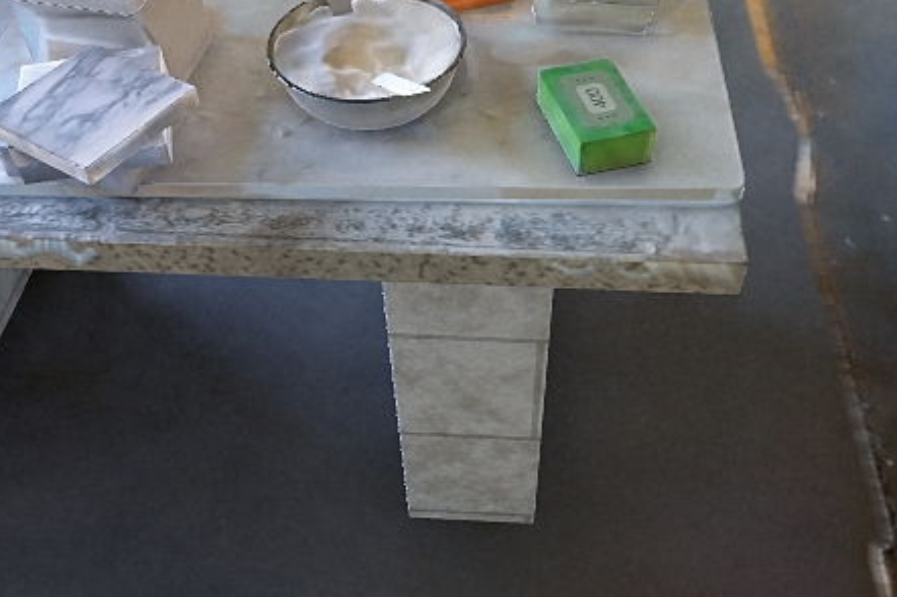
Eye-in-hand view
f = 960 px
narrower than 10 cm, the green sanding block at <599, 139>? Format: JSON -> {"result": true}
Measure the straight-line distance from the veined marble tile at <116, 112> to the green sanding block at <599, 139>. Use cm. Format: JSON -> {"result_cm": 32.8}
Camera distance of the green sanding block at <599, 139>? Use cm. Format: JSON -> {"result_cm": 67.3}
